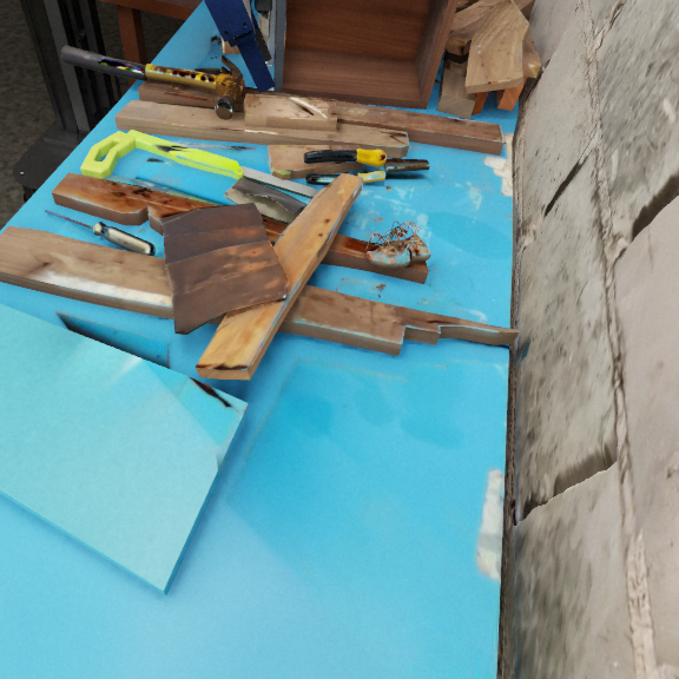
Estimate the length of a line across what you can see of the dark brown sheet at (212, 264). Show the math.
Physical span ≈ 13.5 cm
Endpoints: (168, 278), (273, 247)
Apparent span = sqrt((273 - 168)^2 + (278 - 247)^2) = 109 px
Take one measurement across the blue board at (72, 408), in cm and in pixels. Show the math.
Physical span ≈ 17.9 cm
Endpoints: (15, 502), (111, 346)
Apparent span = sqrt((111 - 15)^2 + (502 - 346)^2) = 183 px
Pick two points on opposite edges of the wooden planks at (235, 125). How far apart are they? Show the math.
Physical span ≈ 48.9 cm
Endpoints: (115, 114), (408, 143)
Apparent span = sqrt((408 - 115)^2 + (143 - 114)^2) = 294 px
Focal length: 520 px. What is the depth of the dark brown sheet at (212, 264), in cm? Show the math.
Distance = focal length * physical span / apparent span = 520 * 13.5 / 109 = 64.4 cm
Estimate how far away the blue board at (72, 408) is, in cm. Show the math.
Distance = focal length * physical span / apparent span = 520 * 17.9 / 183 = 50.9 cm
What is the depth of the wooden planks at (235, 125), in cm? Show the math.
Distance = focal length * physical span / apparent span = 520 * 48.9 / 294 = 86.5 cm
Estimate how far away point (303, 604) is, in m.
0.46
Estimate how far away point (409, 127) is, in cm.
91.6
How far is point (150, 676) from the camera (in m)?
0.42
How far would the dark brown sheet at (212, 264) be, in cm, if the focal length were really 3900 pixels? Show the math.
Distance = focal length * physical span / apparent span = 3900 * 13.5 / 109 = 483.0 cm
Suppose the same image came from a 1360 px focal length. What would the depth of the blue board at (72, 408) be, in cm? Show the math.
Distance = focal length * physical span / apparent span = 1360 * 17.9 / 183 = 133.0 cm
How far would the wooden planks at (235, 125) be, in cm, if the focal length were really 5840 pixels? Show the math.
Distance = focal length * physical span / apparent span = 5840 * 48.9 / 294 = 971.3 cm
